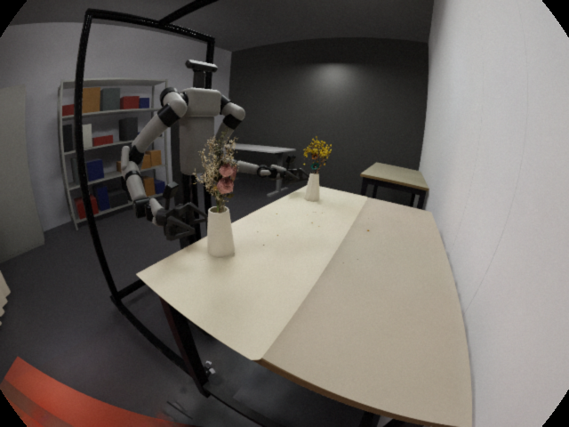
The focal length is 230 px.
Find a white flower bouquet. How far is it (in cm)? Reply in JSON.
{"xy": [223, 184], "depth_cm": 48.9}
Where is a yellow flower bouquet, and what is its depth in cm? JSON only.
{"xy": [315, 165], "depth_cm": 106.9}
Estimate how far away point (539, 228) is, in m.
0.23
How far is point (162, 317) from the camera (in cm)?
125.5
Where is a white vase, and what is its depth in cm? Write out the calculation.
Position in the image: (221, 237)
Edges: (207, 232), (232, 232)
Span in the image = 232 − 207 = 25 px
Real span ≈ 6.8 cm
Depth = focal length × real span / span in the image = 230 × 6.8 / 25 = 62.6 cm
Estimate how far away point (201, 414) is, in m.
0.71
